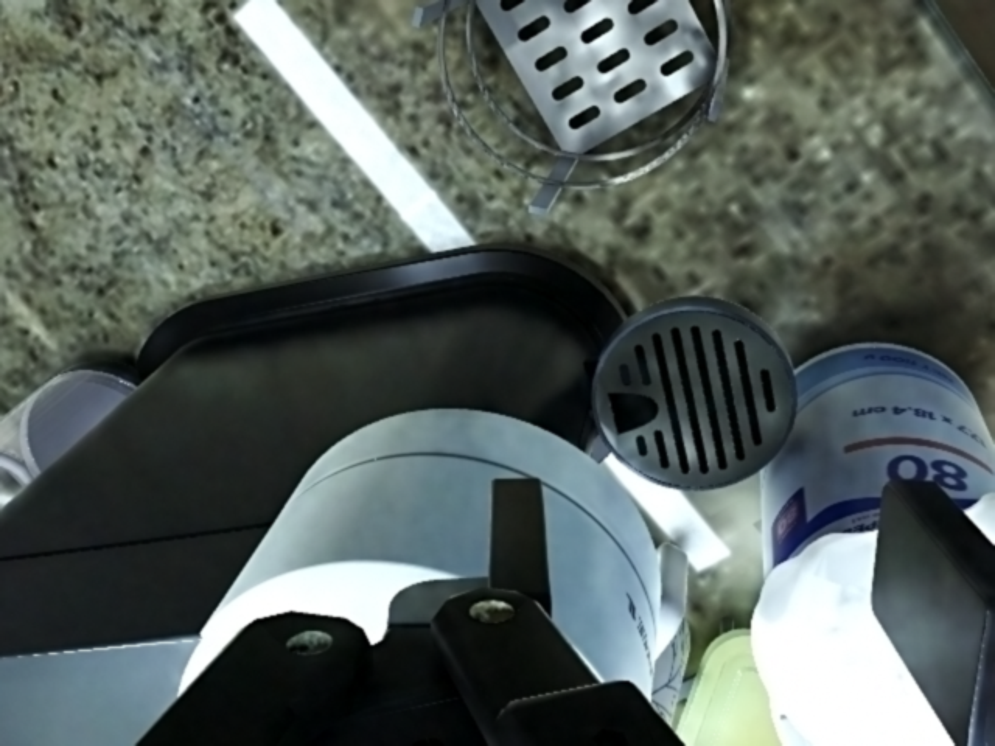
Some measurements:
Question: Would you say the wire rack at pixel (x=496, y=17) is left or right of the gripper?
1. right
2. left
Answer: 2

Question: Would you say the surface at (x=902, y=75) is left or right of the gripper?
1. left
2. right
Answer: 2

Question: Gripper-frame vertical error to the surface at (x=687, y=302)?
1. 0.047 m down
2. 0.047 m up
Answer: 1

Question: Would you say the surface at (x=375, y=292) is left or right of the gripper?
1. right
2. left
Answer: 2

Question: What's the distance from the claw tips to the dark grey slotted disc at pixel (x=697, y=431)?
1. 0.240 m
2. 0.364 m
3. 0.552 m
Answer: 2

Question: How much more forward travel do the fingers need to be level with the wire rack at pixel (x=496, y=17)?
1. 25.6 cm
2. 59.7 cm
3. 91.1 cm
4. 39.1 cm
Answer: 4

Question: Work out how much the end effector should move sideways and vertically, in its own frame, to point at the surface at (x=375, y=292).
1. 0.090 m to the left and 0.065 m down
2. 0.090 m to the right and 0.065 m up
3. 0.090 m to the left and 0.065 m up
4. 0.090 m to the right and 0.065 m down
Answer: 1

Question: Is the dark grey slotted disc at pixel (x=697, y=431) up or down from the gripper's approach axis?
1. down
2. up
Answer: 1

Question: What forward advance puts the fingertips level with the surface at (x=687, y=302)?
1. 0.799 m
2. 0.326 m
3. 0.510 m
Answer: 2

